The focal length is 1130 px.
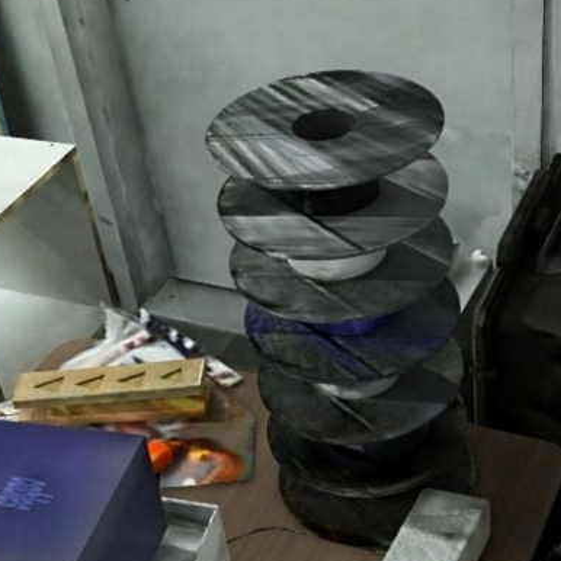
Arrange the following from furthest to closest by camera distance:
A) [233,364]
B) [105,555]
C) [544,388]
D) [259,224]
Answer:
[233,364], [544,388], [259,224], [105,555]

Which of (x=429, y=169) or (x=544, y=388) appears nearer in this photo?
(x=429, y=169)

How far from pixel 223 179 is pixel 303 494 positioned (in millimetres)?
1433

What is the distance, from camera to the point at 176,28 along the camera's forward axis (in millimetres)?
2318

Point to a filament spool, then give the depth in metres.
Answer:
(291, 154), 0.909 metres

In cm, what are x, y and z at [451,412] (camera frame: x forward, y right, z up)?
(112.6, 17.2, -13.3)

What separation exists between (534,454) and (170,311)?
1586 mm

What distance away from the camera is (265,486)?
3.860 ft

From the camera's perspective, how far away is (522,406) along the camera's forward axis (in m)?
1.646

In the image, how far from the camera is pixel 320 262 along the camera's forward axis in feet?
3.217

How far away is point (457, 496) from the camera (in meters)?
1.061

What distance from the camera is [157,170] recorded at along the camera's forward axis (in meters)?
2.582

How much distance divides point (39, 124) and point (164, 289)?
507 mm

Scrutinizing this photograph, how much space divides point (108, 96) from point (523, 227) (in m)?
1.066

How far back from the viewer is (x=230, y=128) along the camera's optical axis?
95.8 centimetres

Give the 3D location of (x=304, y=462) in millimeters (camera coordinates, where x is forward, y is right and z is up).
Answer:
(1095, 24, -178)

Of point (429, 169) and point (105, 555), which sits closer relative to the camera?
point (105, 555)

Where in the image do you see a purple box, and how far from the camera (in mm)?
[3,507], 848 mm

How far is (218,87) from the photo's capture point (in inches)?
92.92
